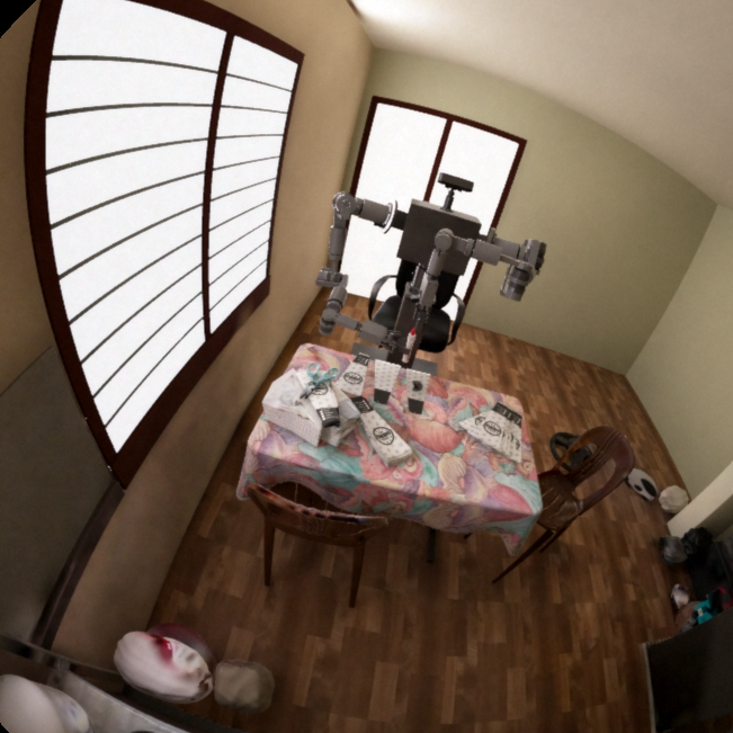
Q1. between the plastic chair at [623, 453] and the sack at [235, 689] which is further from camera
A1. The plastic chair.

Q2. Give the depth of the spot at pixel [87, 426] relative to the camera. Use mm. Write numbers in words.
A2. Seven hundred fifty-six millimetres.

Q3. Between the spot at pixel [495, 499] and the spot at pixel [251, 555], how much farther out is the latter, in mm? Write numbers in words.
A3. Three hundred seventy-three millimetres.

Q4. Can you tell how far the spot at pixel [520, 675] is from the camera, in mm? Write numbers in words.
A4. One thousand one hundred fifty-one millimetres.

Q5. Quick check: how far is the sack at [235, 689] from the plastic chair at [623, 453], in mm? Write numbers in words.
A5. One thousand eight hundred fifty-seven millimetres.

